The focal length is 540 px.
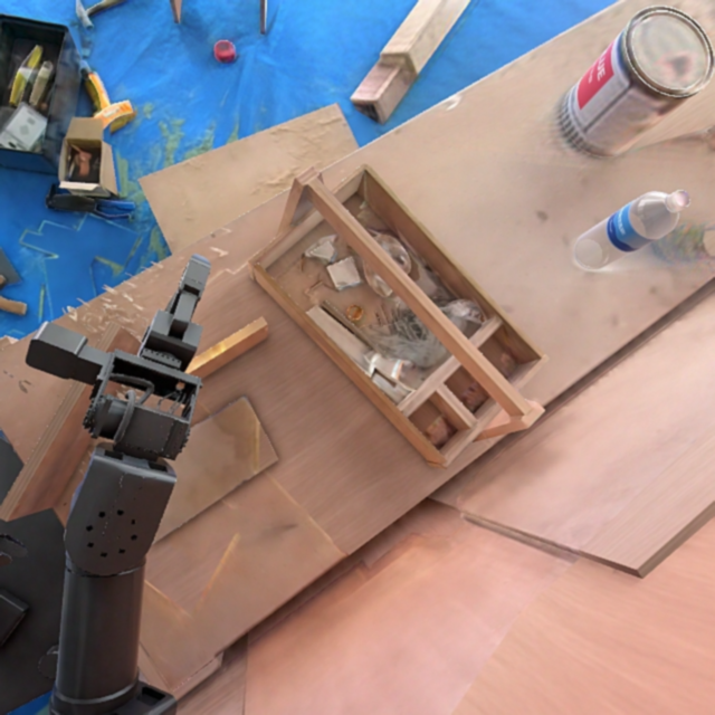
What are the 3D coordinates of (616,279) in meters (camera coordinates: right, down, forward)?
(0.523, -0.157, 1.100)

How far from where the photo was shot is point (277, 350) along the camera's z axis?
96.6 cm

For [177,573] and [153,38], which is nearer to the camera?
[177,573]

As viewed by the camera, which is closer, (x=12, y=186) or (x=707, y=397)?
(x=707, y=397)

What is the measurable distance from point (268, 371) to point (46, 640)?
0.83 metres

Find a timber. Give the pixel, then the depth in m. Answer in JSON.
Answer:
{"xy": [432, 17], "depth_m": 1.824}

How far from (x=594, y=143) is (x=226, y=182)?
948mm

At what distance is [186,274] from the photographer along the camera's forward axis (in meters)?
0.65

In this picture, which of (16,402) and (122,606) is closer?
(122,606)

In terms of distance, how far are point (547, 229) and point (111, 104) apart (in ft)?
4.62

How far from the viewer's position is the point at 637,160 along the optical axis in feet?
3.78

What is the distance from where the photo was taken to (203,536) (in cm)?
89.9

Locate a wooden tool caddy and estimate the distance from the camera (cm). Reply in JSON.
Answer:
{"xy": [475, 372], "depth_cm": 83.4}

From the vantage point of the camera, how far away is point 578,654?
42.7 cm

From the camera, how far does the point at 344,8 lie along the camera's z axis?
6.194ft

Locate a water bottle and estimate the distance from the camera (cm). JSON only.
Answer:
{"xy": [664, 210], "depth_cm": 87.5}

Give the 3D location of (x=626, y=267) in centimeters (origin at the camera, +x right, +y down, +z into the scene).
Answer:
(54.7, -18.3, 110.8)

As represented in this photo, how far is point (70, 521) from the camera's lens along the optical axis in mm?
479

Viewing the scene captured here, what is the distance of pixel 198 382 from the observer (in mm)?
614

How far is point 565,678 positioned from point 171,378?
0.47 metres
